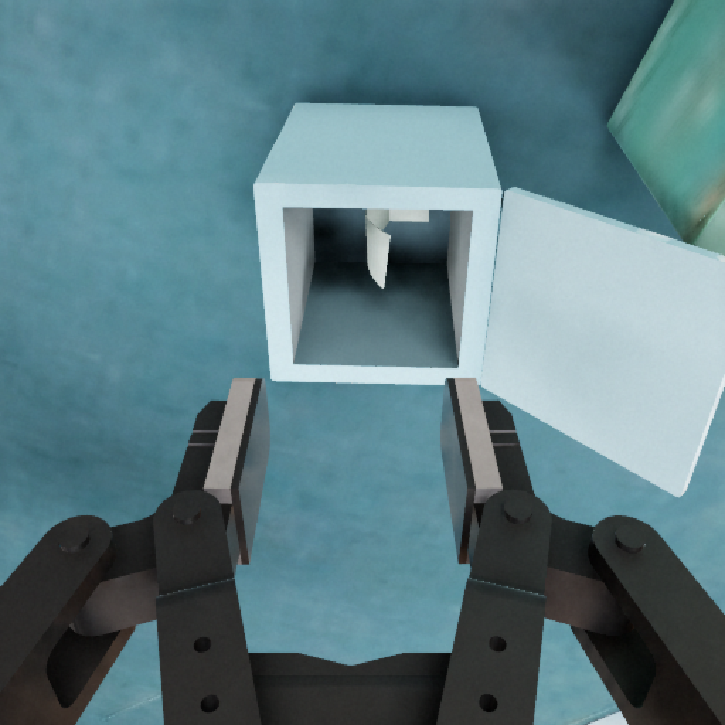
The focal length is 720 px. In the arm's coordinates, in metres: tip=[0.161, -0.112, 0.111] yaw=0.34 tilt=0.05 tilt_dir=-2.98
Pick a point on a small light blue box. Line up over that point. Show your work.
Small light blue box: at (585, 363)
Going straight down, the gripper lands at: (369, 243)
Offset right in the picture: about 0.063 m
Offset up in the picture: about -0.010 m
Picture right, in the arm's axes = (cos(yaw), sin(yaw)) = (cos(0.34), sin(0.34)) = (0.943, 0.333)
Picture up, in the arm's axes = (-sin(yaw), cos(yaw)) = (-0.333, 0.943)
Move = offset right * picture right + offset up * picture up = 0.063 * (0.943, 0.333) + (-0.010) * (-0.333, 0.943) = (0.063, 0.012) m
Target = tip + move = (0.161, -0.112) + (0.063, 0.012) = (0.224, -0.100) m
Distance to move = sqrt(0.063^2 + 0.012^2) = 0.064 m
Lined up before the move (within 0.02 m)? 0.064 >= 0.02, so no
